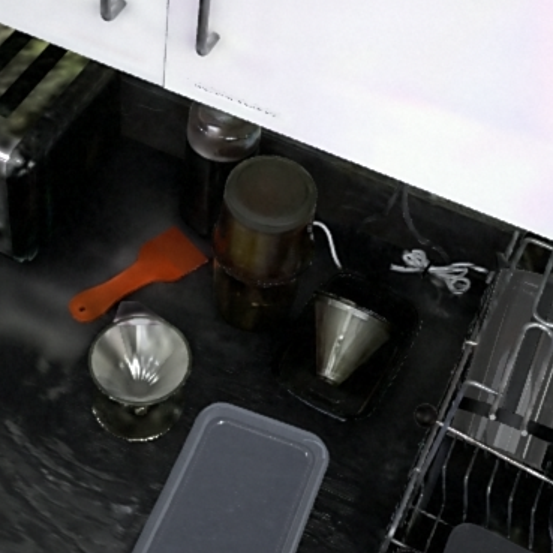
- the metal funnel at [137, 370] aperture needed: 0.3 ft
- length estimate for the metal funnel at [137, 370]: 0.5 ft
